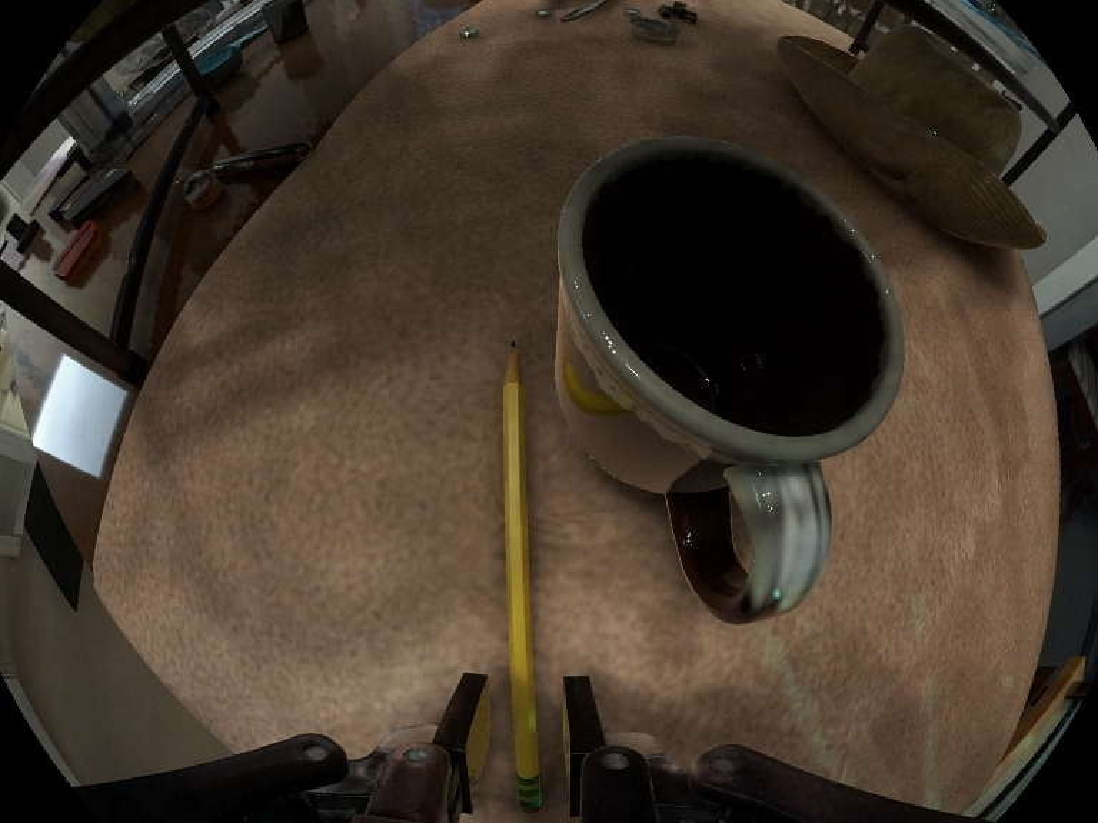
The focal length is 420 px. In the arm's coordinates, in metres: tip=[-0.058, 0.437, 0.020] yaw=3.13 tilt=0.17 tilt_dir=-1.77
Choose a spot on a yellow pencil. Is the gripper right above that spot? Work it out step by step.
Yellow pencil: at (515, 460)
Going straight down, the gripper lands at: (528, 685)
Gap right in the picture ≈ -0.004 m
Gap up in the picture ≈ 0.074 m
Picture right, in the arm's axes = (cos(yaw), sin(yaw)) = (cos(3.13), sin(3.13)) = (-1.000, 0.012)
Picture up, in the arm's axes = (-sin(yaw), cos(yaw)) = (-0.012, -1.000)
Move = gap right × picture right + gap up × picture up = -0.004 × (-1.000, 0.012) + 0.074 × (-0.012, -1.000) = (0.003, -0.074) m
New position = tip + move = (-0.058, 0.437) + (0.003, -0.074) = (-0.055, 0.363) m
Length of the move = √(0.003² + (-0.074)²) = 0.074 m
Lined up (within 0.02 m)? 0.074 ≥ 0.02, so no
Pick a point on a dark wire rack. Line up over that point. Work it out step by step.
Dark wire rack: at (133, 367)
Going straight down, the gripper lands at: (528, 685)
Gap right in the picture ≈ -0.211 m
Gap up in the picture ≈ 0.114 m
Picture right, in the arm's axes = (cos(yaw), sin(yaw)) = (cos(3.13), sin(3.13)) = (-1.000, 0.012)
Picture up, in the arm's axes = (-sin(yaw), cos(yaw)) = (-0.012, -1.000)
Move = gap right × picture right + gap up × picture up = -0.211 × (-1.000, 0.012) + 0.114 × (-0.012, -1.000) = (0.210, -0.117) m
New position = tip + move = (-0.058, 0.437) + (0.210, -0.117) = (0.152, 0.320) m
Length of the move = √(0.210² + (-0.117)²) = 0.240 m
Lined up before the move (within 0.02 m)? 0.240 ≥ 0.02, so no
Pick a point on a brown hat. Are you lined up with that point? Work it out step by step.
Brown hat: at (902, 126)
Going straight down, the gripper lands at: (528, 685)
Gap right in the picture ≈ 0.221 m
Gap up in the picture ≈ 0.259 m
Picture right, in the arm's axes = (cos(yaw), sin(yaw)) = (cos(3.13), sin(3.13)) = (-1.000, 0.012)
Picture up, in the arm's axes = (-sin(yaw), cos(yaw)) = (-0.012, -1.000)
Move = gap right × picture right + gap up × picture up = 0.221 × (-1.000, 0.012) + 0.259 × (-0.012, -1.000) = (-0.224, -0.256) m
New position = tip + move = (-0.058, 0.437) + (-0.224, -0.256) = (-0.282, 0.181) m
Length of the move = √((-0.224)² + (-0.256)²) = 0.340 m
Lined up (within 0.02 m)? 0.340 ≥ 0.02, so no
